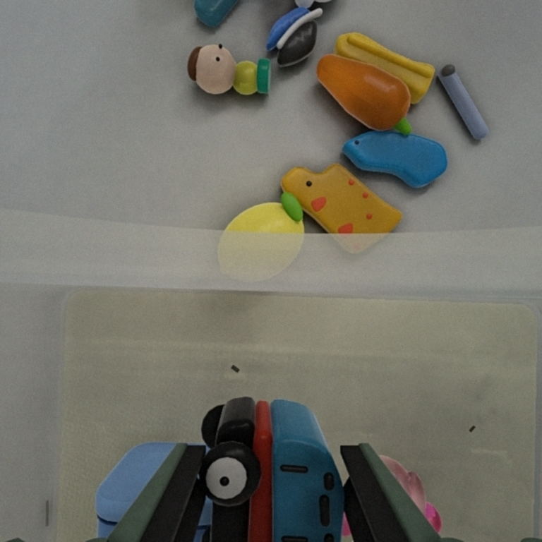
- Could you estimate how far the orange toy carrot near column 347, row 77 is from the camera (inches)? Leave out the unit.
= 7.6
- I'm trying to figure out if point column 104, row 55 or point column 300, row 534 is closer to the camera. Which?
= point column 300, row 534
- Please tell me the depth of point column 97, row 74 as seen from the camera. Measure in inches. Leave out the unit.
= 8.7
